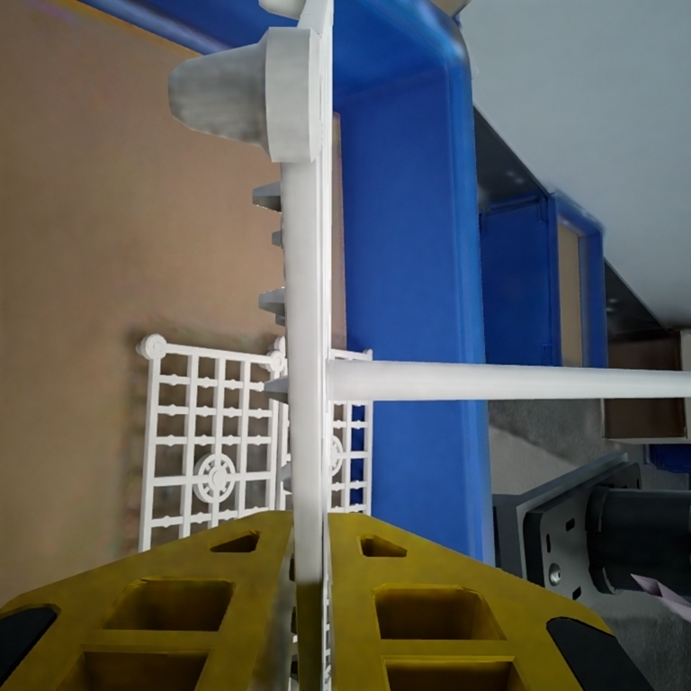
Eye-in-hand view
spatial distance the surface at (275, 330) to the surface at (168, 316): 55 millimetres.
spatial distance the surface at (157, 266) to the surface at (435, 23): 160 millimetres.
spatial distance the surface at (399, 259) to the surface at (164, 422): 134 millimetres.
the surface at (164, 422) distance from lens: 249 millimetres.
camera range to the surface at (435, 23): 301 millimetres.
